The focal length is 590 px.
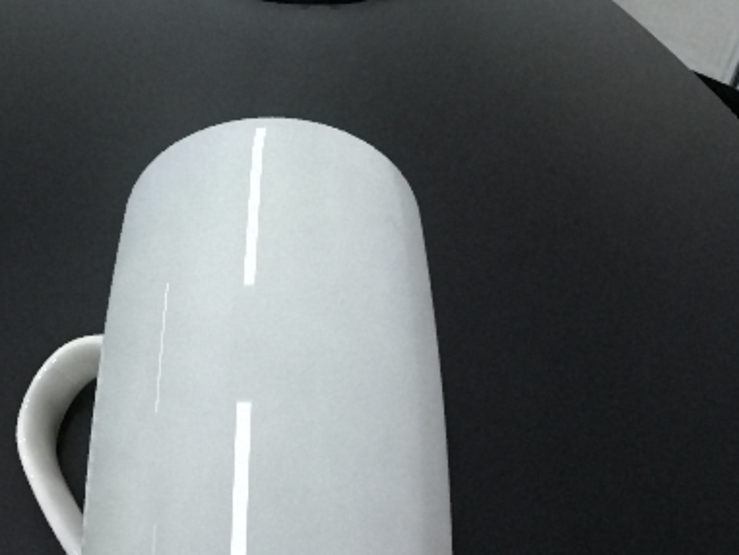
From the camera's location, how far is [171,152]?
13.4 centimetres

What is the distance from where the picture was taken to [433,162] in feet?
0.93

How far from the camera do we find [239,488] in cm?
8.1

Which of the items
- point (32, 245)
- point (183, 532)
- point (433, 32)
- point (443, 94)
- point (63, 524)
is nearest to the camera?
point (183, 532)

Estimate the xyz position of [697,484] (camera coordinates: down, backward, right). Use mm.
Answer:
(68, -173, 115)

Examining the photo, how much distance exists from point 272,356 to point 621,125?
330 mm

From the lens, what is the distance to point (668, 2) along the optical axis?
1139mm

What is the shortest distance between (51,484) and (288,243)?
0.300 ft

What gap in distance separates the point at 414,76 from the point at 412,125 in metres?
0.06

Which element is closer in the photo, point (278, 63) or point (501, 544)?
point (501, 544)

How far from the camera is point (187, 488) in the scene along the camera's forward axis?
8.1 cm

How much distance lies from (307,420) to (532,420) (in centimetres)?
11.7

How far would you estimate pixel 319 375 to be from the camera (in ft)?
0.31

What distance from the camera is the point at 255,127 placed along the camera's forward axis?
131mm

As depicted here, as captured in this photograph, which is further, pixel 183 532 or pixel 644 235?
pixel 644 235

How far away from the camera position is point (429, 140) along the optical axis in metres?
0.30

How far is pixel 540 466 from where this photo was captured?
17.2 cm

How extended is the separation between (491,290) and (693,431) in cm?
9.5

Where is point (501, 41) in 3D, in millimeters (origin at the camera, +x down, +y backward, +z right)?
(-179, -421, 106)

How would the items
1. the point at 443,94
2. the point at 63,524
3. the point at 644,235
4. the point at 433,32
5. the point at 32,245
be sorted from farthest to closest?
1. the point at 433,32
2. the point at 443,94
3. the point at 644,235
4. the point at 32,245
5. the point at 63,524

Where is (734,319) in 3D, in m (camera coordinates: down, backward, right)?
(0.017, -0.233, 0.167)

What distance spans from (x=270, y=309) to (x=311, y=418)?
2.1 centimetres

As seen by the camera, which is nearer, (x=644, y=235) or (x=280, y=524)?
(x=280, y=524)
